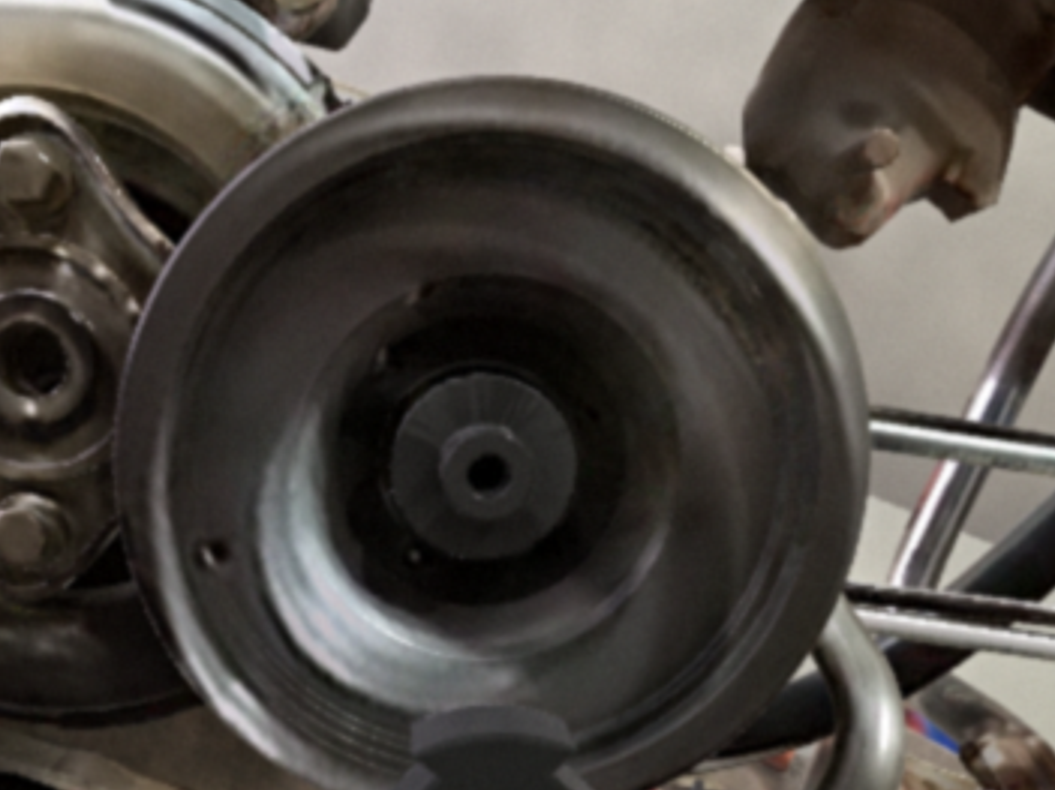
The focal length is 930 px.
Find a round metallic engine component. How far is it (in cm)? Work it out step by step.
Pixel: (446, 223)
Opposite edges: (114, 446), (870, 437)
Size in the image = sqrt((870 - 114)^2 + (446 - 437)^2) = 756 px
Physical size ≈ 10.4 cm
Distance = focal length * physical size / size in the image = 930 * 10.4 / 756 = 12.8 cm
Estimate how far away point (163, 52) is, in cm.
14.3
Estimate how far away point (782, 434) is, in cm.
13.4
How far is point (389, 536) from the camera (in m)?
0.153
